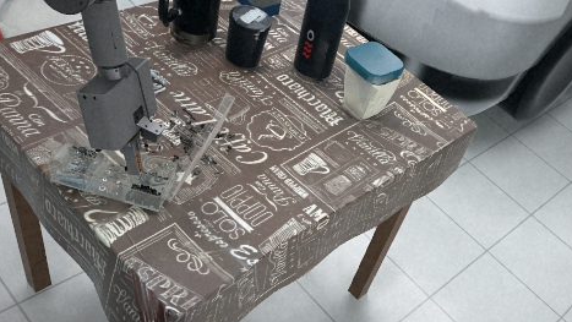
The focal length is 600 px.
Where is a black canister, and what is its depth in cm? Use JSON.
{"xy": [249, 48], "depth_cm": 122.8}
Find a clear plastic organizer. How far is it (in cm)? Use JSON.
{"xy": [102, 163], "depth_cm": 95.9}
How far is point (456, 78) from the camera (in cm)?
218.3
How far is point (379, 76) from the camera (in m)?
1.157
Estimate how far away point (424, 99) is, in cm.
137.3
